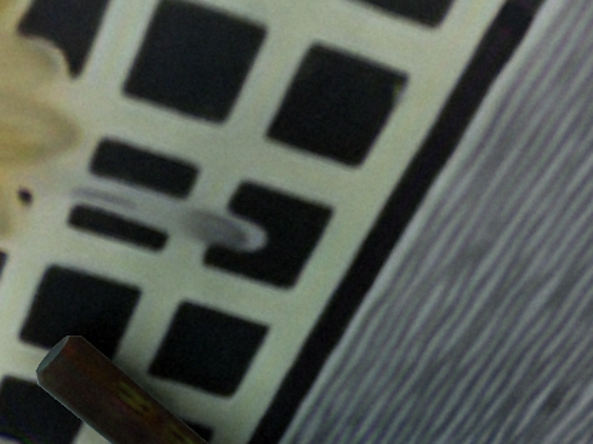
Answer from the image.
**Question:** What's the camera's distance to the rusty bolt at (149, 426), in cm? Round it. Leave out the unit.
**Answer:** 12

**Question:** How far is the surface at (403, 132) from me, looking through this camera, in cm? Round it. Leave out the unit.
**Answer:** 11

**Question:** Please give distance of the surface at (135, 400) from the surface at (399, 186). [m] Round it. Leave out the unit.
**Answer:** 0.05

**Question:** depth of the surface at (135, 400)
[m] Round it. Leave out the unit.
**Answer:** 0.12

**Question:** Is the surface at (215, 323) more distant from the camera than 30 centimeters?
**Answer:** No

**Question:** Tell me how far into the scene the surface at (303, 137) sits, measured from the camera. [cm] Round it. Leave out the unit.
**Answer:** 11

